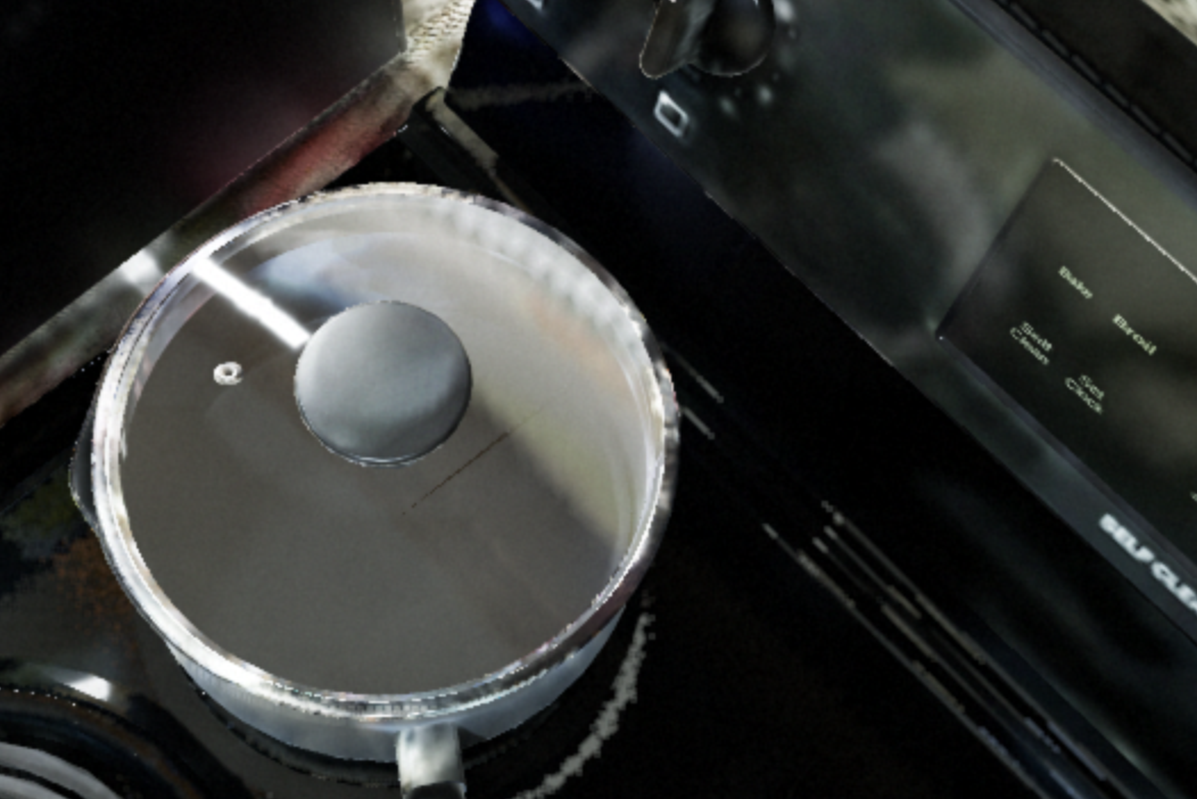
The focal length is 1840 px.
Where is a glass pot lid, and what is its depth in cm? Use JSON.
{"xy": [365, 490], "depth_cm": 63.5}
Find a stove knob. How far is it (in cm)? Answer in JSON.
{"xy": [713, 35], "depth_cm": 59.3}
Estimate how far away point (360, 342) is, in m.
0.615
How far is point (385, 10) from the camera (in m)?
0.838
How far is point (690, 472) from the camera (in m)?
0.774
